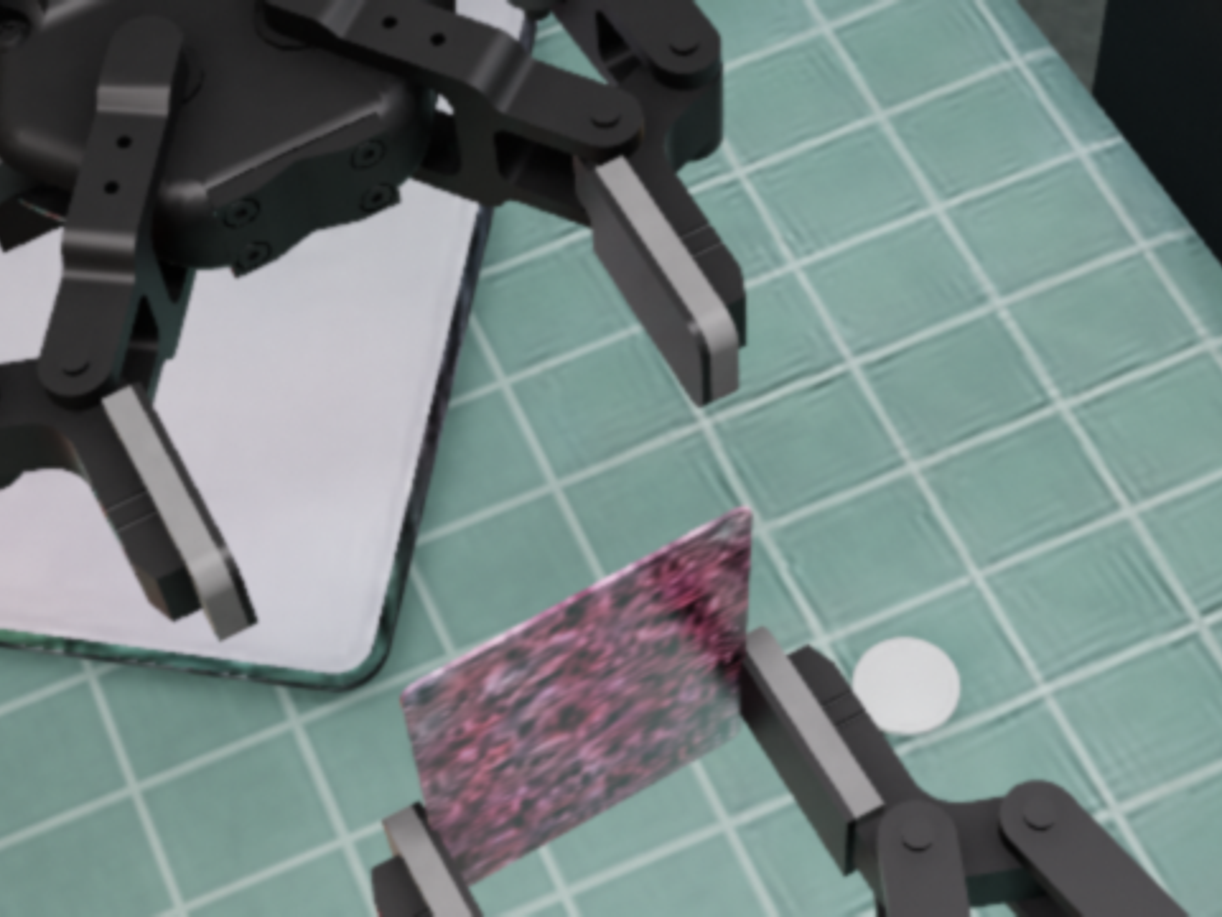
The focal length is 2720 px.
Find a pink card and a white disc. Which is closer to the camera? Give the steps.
Pink card: at (625, 714), depth ≈ 42.5 cm
White disc: at (899, 689), depth ≈ 73.6 cm
Depths: 42.5 < 73.6
Closer to the camera: pink card
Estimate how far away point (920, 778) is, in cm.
72.6
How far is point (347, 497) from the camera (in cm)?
78.2
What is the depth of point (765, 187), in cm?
82.9
